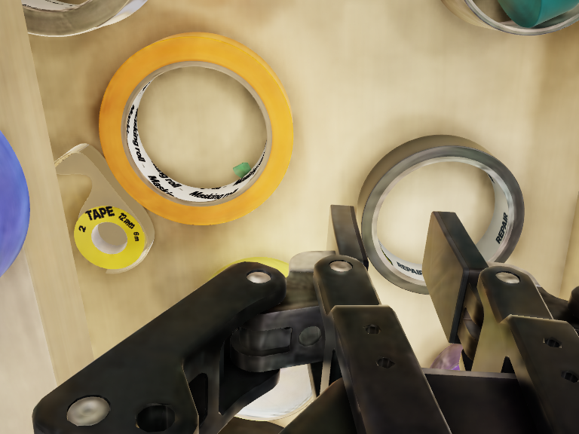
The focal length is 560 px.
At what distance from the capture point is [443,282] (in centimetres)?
14.9

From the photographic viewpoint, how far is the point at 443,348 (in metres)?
0.391

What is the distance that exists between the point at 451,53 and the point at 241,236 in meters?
0.165

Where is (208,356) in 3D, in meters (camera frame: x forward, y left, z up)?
(0.102, 0.015, -0.025)

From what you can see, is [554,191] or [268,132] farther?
[554,191]

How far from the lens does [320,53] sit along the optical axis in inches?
12.34

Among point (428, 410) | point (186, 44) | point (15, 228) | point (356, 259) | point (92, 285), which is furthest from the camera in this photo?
point (92, 285)

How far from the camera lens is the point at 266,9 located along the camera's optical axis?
0.999 feet

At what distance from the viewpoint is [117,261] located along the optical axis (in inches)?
13.73

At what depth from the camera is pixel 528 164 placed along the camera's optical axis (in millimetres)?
339

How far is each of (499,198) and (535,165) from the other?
0.100 feet

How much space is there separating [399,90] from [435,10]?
45 millimetres

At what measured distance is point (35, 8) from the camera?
0.260 meters

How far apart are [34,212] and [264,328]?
119 mm

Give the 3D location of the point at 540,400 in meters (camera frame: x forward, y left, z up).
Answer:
(0.084, -0.038, -0.027)

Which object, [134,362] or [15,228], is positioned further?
[15,228]

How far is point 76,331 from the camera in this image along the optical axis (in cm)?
23.2
